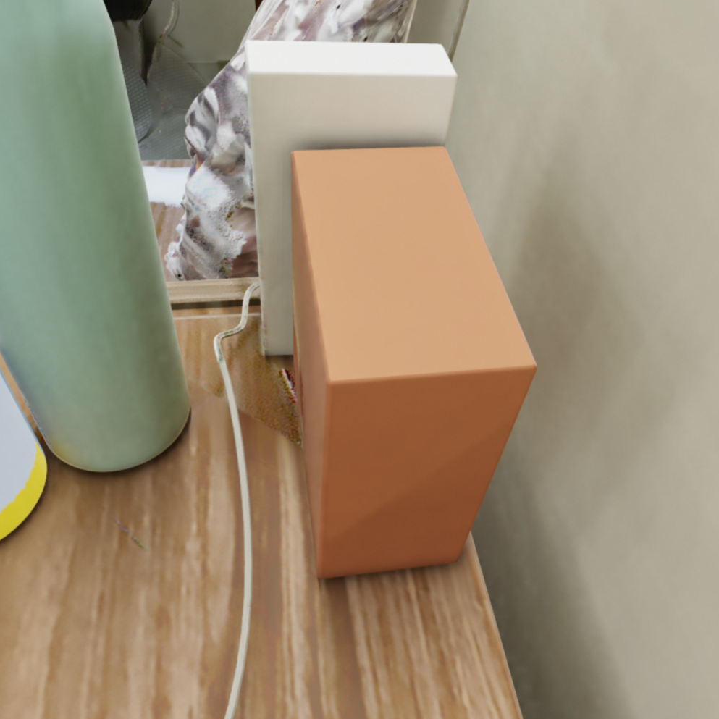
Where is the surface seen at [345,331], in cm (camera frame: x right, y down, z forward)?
(-0.3, -0.7, 16.3)

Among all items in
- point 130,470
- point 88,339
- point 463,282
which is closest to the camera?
point 463,282

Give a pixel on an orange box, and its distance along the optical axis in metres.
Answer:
[404, 492], 0.195 metres

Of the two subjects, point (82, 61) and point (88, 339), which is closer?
point (82, 61)

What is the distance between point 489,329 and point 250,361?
0.501 ft

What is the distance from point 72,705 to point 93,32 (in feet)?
0.614

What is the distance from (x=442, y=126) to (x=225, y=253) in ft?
0.758

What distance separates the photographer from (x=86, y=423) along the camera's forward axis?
229 millimetres

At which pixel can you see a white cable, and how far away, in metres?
(248, 608), 0.214 metres

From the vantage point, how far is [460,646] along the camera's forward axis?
0.223 m

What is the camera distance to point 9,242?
170 mm

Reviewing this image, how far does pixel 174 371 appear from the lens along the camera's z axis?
245 millimetres

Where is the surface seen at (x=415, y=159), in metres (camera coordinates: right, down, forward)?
(0.018, -0.062, 0.212)

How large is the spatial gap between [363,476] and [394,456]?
1.2 centimetres

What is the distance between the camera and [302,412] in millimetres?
250

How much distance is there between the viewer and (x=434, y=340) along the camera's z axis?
162mm

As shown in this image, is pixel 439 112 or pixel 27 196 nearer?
pixel 27 196

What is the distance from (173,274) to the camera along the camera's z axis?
0.483 metres

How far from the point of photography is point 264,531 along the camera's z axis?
0.245m
